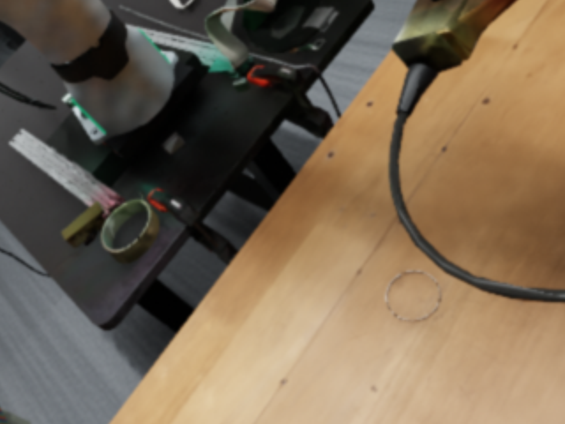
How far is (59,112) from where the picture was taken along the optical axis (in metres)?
1.119

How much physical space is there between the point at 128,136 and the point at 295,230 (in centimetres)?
32.0

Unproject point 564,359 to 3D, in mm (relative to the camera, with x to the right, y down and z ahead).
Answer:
(209, 108, 506)

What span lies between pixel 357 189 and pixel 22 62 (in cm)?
101.2

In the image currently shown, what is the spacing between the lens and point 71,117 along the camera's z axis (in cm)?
99.4

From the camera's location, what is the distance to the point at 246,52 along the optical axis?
0.869 meters

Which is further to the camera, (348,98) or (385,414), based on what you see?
(348,98)

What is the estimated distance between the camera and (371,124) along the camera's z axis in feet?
2.357

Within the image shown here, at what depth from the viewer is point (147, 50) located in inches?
33.39

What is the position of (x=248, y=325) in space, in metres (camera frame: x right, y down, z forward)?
(-0.038, 0.116, 0.644)

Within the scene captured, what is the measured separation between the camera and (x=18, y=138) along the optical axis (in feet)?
3.626

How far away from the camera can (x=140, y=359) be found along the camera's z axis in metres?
1.813

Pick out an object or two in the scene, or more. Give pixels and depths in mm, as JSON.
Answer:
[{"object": "tape roll", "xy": [145, 244], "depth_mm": 791}]

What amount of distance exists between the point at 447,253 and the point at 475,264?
2.7 centimetres

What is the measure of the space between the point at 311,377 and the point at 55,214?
545 mm

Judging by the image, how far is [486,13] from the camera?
12.17 inches

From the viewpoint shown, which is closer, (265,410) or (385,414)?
(385,414)
